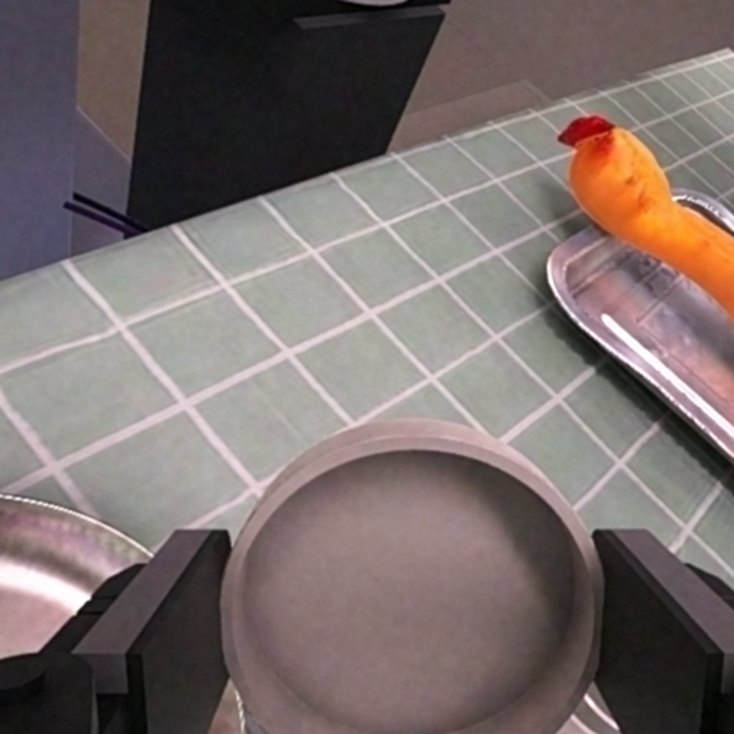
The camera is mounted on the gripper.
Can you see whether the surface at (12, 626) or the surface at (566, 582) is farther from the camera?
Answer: surface at (12, 626)
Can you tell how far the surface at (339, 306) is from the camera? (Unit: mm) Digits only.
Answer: 302
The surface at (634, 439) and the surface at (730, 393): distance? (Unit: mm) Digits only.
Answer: 83
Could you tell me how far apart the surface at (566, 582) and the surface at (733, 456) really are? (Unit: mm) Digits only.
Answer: 241
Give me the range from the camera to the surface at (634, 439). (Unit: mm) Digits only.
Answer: 316
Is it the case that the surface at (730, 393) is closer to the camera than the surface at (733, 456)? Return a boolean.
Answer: False
